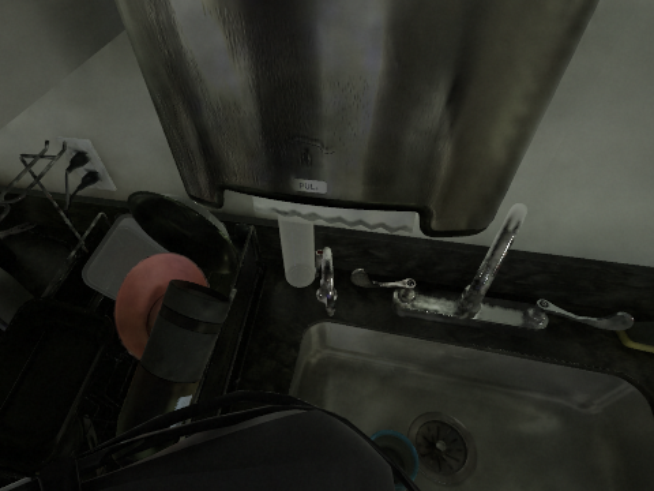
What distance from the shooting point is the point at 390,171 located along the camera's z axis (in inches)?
13.01

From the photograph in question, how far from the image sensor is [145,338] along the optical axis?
0.517 metres

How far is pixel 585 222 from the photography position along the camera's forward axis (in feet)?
1.975

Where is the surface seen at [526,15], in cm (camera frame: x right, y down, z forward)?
(11.7, -13.7, 24.0)

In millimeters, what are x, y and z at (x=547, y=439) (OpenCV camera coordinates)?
(380, 340, 711)

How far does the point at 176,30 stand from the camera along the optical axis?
0.270 m

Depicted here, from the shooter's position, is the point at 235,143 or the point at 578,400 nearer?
the point at 235,143

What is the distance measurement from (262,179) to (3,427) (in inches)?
18.22

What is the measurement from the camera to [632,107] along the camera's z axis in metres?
0.466

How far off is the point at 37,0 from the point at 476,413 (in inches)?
33.71

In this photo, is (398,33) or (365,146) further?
(365,146)

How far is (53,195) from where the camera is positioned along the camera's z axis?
75.6 centimetres

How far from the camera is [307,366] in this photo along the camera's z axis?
76.5 centimetres

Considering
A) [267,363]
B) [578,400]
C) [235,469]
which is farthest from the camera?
[578,400]

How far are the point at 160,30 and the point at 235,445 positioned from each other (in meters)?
0.289

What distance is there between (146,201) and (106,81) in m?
0.191

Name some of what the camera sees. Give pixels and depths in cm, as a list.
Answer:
- black tray [40, 348]: 48.7 cm
- faucet handle [360, 276]: 63.5 cm

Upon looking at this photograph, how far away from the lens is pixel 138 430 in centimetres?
13.6
